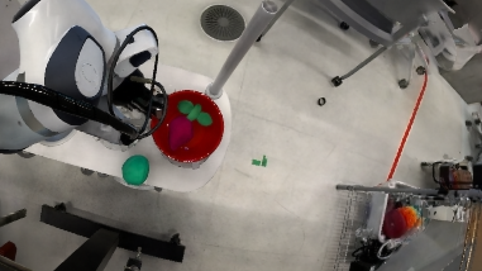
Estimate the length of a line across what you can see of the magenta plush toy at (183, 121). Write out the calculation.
Physical span ≈ 9.3 cm
Endpoints: (168, 134), (201, 108)
Span in the image = √((201 - 168)² + (134 - 108)²) = 42 px
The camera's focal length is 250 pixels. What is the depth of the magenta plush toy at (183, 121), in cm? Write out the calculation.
Distance = focal length · physical span / span in the image = 250 · 9.3 / 42 = 55.4 cm
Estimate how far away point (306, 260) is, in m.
1.205
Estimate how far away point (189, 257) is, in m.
1.014
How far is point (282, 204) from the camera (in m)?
1.161
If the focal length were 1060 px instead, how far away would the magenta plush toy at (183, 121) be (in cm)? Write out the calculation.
Distance = focal length · physical span / span in the image = 1060 · 9.3 / 42 = 234.7 cm
